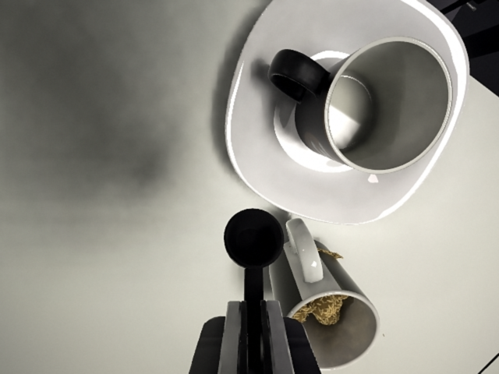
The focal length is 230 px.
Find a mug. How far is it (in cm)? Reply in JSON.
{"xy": [405, 97], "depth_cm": 19.6}
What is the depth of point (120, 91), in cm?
23.0
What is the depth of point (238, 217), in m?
0.099
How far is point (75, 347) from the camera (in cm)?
31.0
